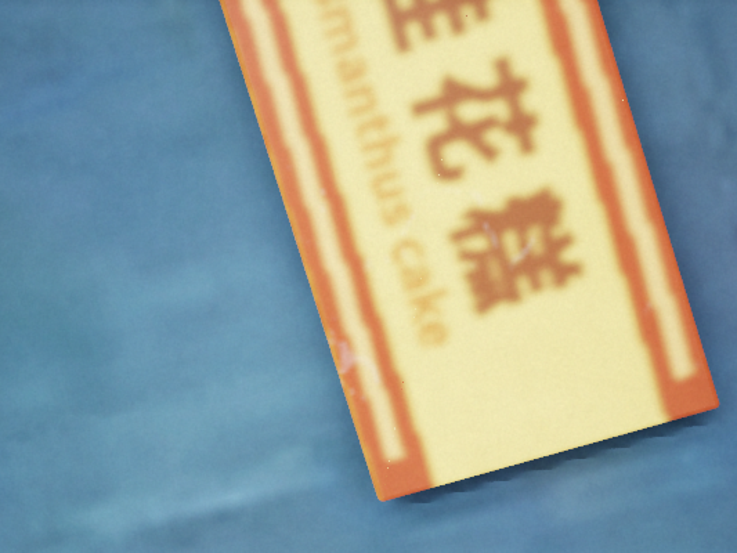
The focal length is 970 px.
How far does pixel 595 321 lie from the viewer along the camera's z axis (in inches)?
6.82

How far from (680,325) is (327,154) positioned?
0.230 ft

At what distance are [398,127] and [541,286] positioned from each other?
0.038 meters

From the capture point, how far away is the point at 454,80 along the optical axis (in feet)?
0.563

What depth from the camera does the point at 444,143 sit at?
0.172m

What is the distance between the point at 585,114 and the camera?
0.171 meters

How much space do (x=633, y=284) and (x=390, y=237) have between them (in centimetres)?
4.4

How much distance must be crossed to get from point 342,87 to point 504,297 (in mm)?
47

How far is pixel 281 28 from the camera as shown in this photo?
0.564 feet

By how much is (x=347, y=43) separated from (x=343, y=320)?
1.94 inches

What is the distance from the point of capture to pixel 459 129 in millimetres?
172

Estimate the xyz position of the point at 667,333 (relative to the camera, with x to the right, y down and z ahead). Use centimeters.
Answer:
(5.3, 1.0, 17.3)

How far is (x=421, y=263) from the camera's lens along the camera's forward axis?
17.3 centimetres

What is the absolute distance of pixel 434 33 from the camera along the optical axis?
0.562 feet

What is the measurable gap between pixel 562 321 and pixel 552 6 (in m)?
0.056

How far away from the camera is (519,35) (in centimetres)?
17.1

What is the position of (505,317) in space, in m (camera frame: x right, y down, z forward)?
(0.025, 0.007, 0.174)

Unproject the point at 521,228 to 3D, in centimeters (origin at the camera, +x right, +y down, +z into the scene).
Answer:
(2.7, -0.8, 17.3)
